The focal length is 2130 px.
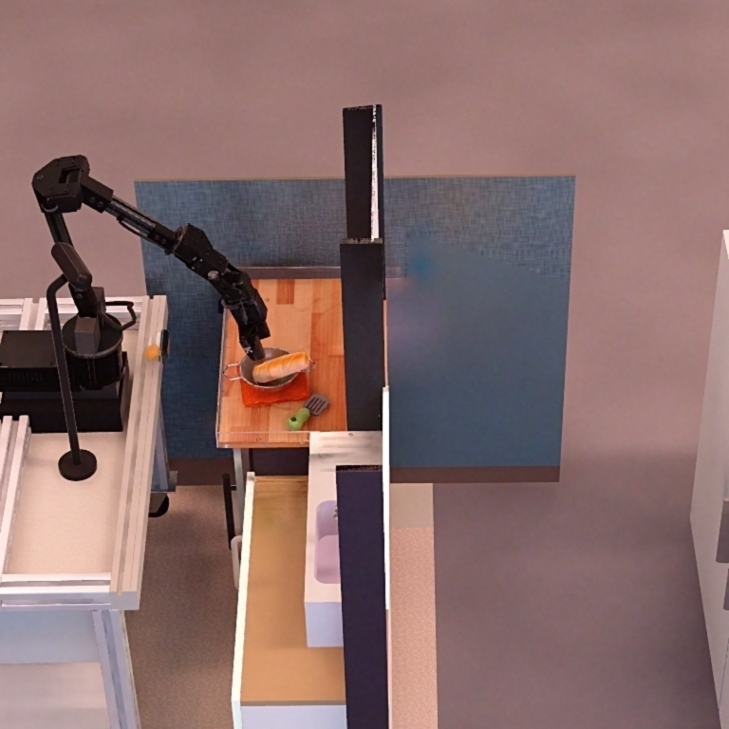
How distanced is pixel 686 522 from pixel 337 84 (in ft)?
5.050

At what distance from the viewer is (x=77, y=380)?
11.017 feet

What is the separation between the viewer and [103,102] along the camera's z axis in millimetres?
4859

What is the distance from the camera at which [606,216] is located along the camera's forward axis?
14.786ft

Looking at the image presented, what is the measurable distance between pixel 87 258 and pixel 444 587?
117.3cm

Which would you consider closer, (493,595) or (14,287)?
(493,595)

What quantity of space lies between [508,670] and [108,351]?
88.3 cm

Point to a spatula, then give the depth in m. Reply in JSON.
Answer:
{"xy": [293, 422], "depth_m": 3.289}

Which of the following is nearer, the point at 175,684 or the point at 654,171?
the point at 175,684

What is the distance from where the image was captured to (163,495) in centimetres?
383.2

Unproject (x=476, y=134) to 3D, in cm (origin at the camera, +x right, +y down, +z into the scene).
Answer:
(24.7, -51.1, 473.5)

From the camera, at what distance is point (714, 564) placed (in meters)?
3.500

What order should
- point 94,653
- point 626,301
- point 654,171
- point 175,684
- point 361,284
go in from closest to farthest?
point 361,284 → point 94,653 → point 175,684 → point 626,301 → point 654,171

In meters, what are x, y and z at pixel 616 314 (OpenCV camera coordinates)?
(0.505, -0.100, 4.273)

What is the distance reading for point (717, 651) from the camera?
348.1cm

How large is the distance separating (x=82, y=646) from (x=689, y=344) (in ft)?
4.784

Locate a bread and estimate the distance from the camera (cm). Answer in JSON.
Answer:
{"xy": [264, 370], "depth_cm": 335.4}

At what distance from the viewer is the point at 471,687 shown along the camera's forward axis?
3575mm

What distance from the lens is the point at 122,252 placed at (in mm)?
4453
